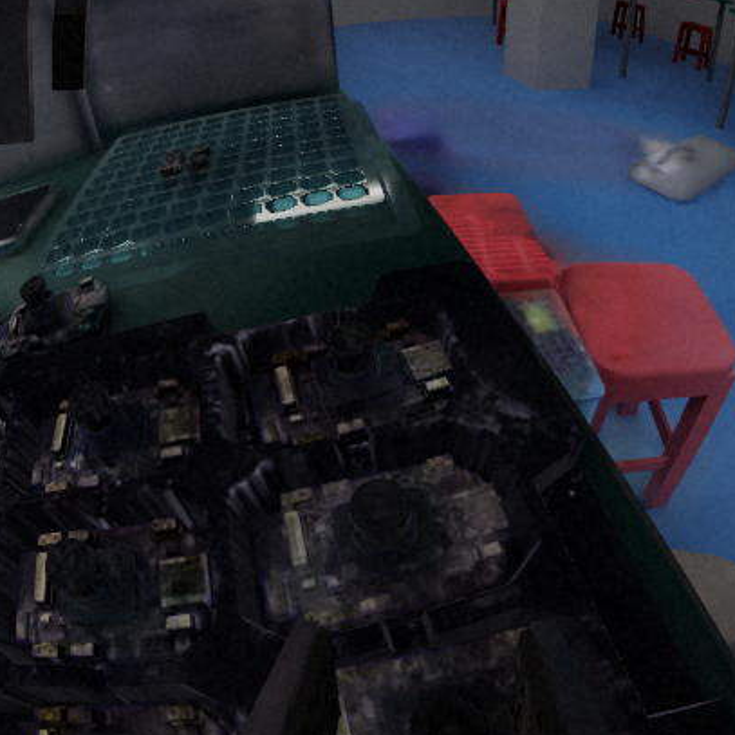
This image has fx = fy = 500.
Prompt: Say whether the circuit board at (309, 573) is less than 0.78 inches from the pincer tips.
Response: No

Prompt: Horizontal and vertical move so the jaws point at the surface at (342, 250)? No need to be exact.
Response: 2 inches left and 3 inches up

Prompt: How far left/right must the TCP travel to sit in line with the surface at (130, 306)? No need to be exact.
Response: 5 inches left

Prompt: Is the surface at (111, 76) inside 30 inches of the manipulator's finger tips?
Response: Yes

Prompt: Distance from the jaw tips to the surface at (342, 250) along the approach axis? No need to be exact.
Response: Approximately 6 inches

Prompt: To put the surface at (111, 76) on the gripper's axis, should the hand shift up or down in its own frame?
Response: Up

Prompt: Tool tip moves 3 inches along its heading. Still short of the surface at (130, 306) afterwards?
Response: Yes

